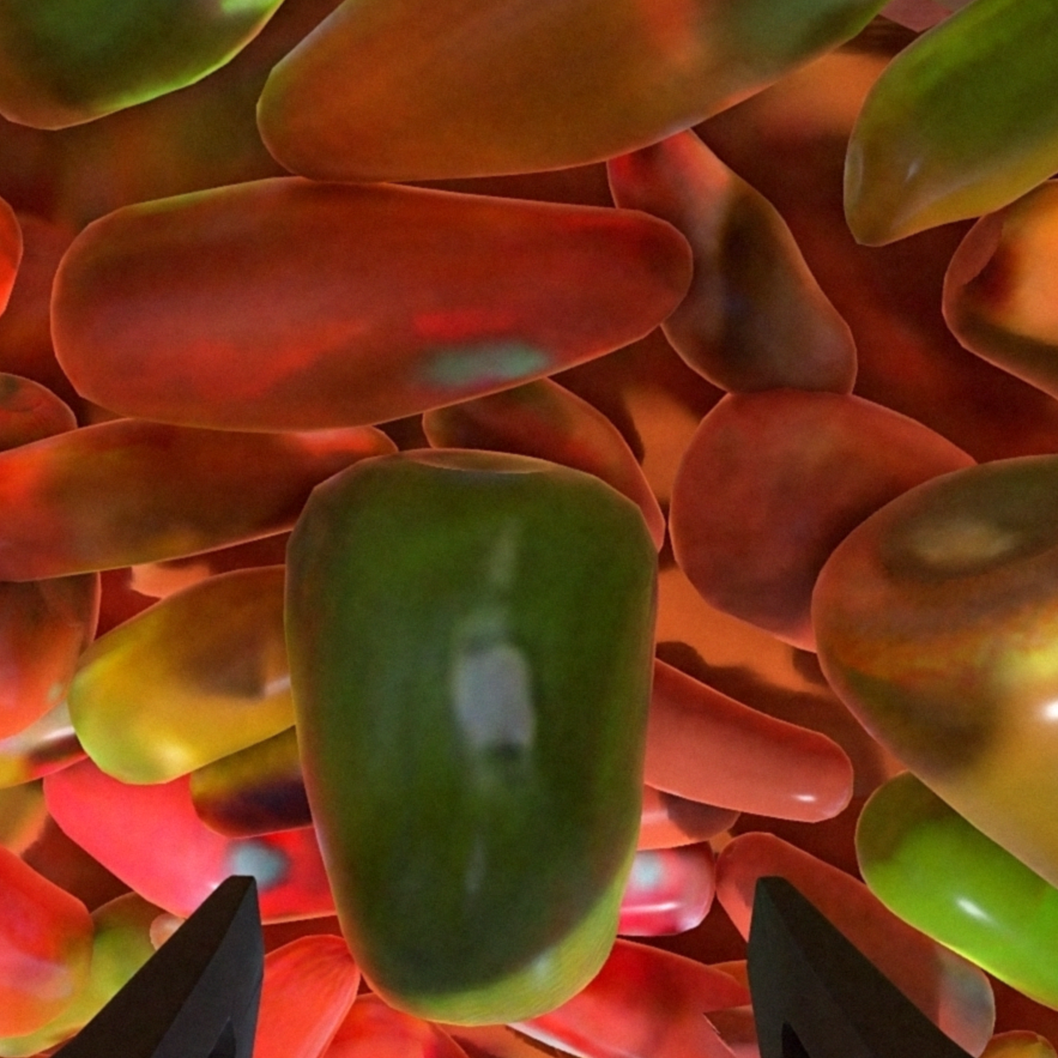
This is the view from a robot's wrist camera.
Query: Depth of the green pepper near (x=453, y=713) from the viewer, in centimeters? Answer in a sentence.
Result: Along the camera's viewing axis, the green pepper near (x=453, y=713) is 11 centimeters out.
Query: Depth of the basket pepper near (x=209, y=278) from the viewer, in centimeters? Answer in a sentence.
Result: Along the camera's viewing axis, the basket pepper near (x=209, y=278) is 12 centimeters out.
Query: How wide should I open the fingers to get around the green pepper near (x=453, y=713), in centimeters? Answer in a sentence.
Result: The green pepper near (x=453, y=713) is roughly 4 centimeters across.
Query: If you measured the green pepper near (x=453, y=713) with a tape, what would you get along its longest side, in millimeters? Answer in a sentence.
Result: Lengthwise, the green pepper near (x=453, y=713) comes in at around 66 millimeters.
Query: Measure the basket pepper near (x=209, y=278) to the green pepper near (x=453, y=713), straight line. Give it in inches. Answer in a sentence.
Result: A straight line from the basket pepper near (x=209, y=278) to the green pepper near (x=453, y=713) would be 2 inches long.
